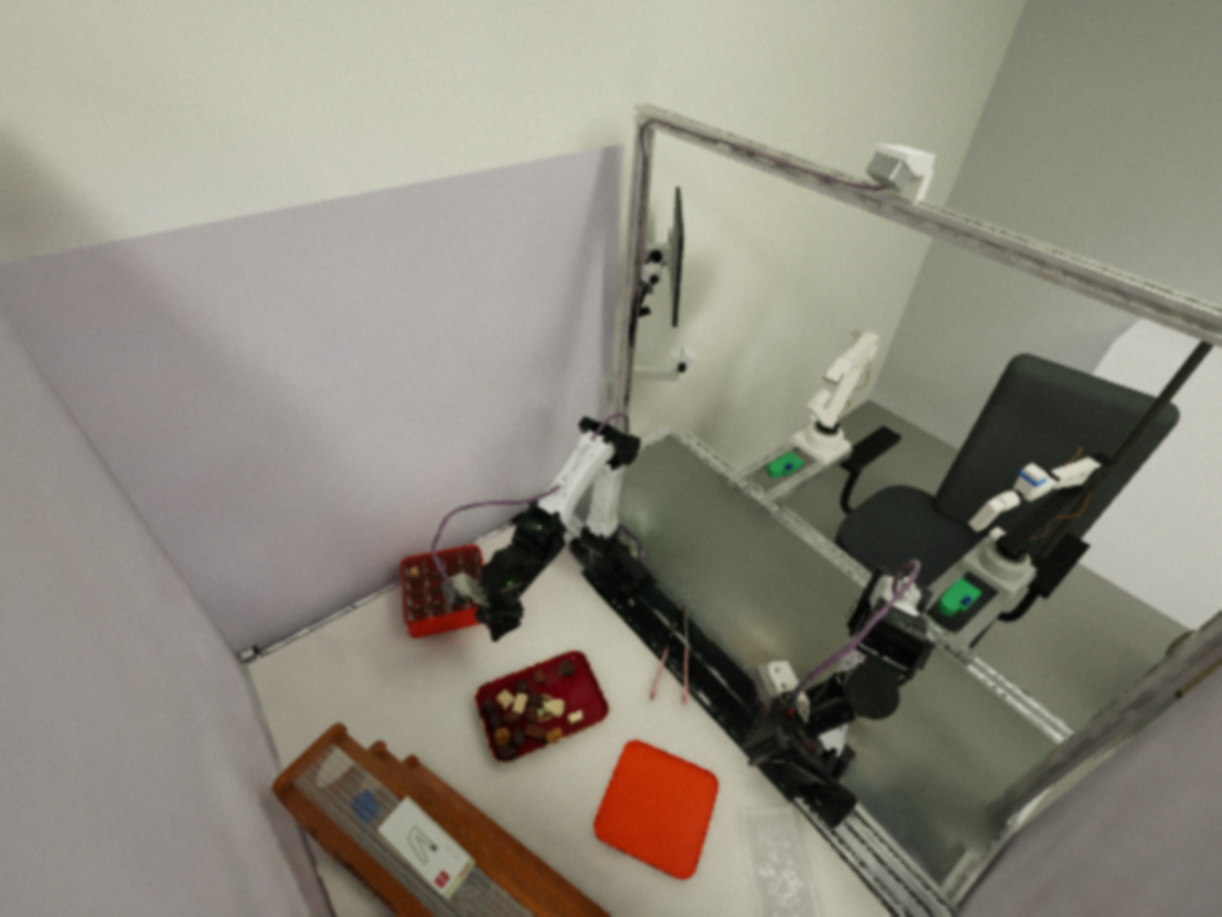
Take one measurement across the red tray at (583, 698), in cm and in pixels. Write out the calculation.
Actual span ≈ 24.3 cm
Edges: (483, 728), (599, 682)
Span in pixels = √((599 − 483)² + (728 − 682)²) = 125 px
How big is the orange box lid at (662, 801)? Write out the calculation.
Actual span ≈ 18.7 cm
Edges: (638, 859), (681, 758)
Span in pixels = √((681 − 638)² + (859 − 758)²) = 110 px
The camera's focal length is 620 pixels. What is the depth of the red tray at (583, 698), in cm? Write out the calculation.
Depth = focal length × actual span ÷ span in pixels = 620 × 24.3 ÷ 125 = 120.5 cm
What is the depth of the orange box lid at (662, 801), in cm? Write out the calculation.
Depth = focal length × actual span ÷ span in pixels = 620 × 18.7 ÷ 110 = 105.4 cm
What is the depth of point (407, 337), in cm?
118.4
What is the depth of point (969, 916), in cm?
94.5
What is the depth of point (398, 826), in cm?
79.3
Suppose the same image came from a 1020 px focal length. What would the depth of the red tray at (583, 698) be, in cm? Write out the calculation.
Depth = focal length × actual span ÷ span in pixels = 1020 × 24.3 ÷ 125 = 198.3 cm
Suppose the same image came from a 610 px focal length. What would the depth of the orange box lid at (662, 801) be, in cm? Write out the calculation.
Depth = focal length × actual span ÷ span in pixels = 610 × 18.7 ÷ 110 = 103.7 cm
